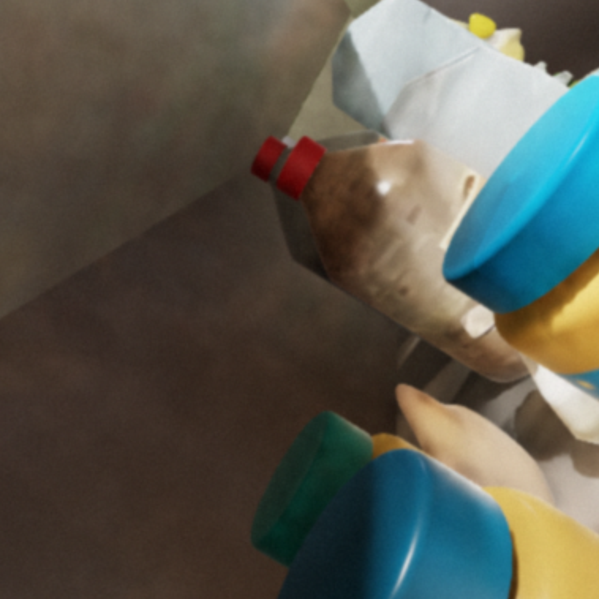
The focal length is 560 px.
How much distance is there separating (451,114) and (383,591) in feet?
2.565

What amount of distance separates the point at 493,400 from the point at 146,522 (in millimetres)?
316

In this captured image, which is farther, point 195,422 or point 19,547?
point 195,422

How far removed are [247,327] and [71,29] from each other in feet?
1.319

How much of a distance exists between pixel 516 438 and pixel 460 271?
29.2cm

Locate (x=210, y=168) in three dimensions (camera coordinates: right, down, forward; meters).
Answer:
(-0.152, -0.208, 0.957)

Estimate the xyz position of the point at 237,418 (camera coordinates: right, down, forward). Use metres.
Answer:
(-0.062, 0.119, 0.531)

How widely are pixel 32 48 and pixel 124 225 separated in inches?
13.58

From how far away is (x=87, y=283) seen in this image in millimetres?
585

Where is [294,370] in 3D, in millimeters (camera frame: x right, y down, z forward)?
(-8, 91, 671)

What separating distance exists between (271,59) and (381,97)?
0.608 feet

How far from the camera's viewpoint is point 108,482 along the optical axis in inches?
14.99

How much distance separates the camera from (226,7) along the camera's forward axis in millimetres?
613

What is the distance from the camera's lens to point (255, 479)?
470 mm

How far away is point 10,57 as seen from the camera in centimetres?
31.2

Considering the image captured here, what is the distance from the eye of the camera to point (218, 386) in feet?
1.831

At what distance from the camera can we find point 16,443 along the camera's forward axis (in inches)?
14.42

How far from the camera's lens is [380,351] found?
34.03 inches

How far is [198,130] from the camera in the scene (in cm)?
75.7
